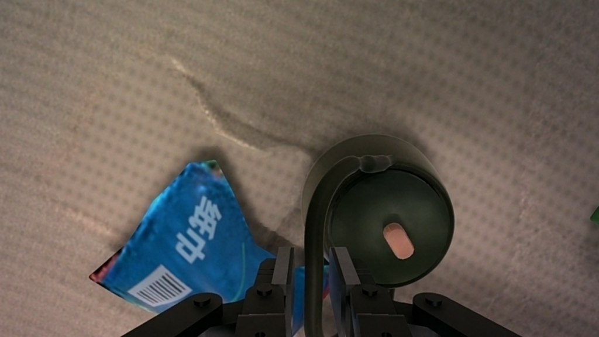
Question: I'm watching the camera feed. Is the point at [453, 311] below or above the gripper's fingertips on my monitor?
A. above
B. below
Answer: B

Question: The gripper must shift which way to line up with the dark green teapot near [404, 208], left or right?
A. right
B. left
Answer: A

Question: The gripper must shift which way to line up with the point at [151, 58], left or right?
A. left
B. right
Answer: A

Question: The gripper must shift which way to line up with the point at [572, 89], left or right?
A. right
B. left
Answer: A

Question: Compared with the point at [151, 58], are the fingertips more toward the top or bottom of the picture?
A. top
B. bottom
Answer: B

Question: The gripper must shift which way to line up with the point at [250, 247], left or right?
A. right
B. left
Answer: B

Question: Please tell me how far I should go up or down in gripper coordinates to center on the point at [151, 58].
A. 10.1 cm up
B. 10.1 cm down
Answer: A

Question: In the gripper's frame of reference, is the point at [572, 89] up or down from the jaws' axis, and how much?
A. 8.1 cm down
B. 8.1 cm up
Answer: B

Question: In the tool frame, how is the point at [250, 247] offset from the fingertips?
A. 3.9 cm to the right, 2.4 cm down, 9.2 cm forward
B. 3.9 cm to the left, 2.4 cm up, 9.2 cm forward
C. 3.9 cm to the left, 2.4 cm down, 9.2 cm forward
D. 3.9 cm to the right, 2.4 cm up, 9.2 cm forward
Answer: C

